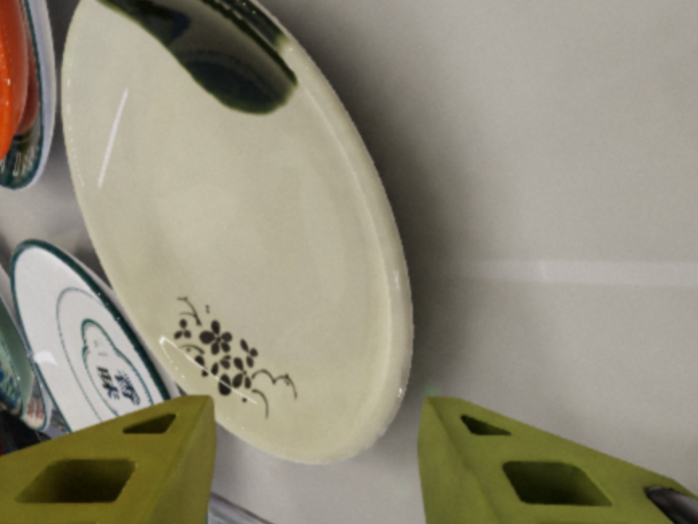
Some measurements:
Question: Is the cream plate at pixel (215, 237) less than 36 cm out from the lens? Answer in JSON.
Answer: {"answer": true}

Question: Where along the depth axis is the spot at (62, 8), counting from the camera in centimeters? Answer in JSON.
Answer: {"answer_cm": 20.8}

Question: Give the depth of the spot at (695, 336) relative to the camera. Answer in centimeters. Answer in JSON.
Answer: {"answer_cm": 10.7}

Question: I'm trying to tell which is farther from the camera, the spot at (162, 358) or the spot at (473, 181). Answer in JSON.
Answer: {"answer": "spot at (162, 358)"}

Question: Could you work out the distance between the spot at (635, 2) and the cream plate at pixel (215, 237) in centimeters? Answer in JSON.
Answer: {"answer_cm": 13.9}

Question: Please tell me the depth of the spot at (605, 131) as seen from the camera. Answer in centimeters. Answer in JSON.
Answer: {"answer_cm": 10.1}

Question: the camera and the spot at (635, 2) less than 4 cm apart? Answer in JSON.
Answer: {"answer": false}

